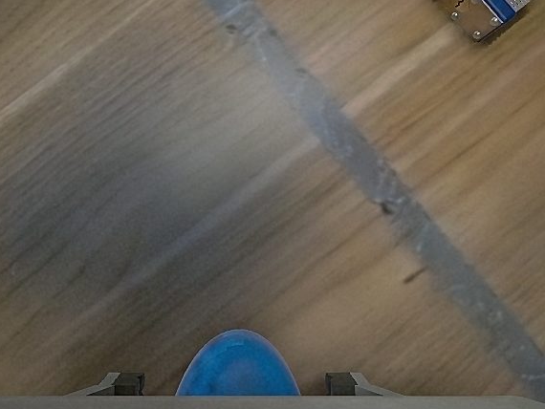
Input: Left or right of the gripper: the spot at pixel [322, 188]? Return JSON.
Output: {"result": "right"}
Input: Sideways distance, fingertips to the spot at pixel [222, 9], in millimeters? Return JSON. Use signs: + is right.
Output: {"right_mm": -7}
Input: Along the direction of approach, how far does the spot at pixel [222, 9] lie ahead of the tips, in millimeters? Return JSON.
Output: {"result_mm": 23}
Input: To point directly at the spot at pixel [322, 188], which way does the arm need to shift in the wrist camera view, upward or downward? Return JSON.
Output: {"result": "up"}
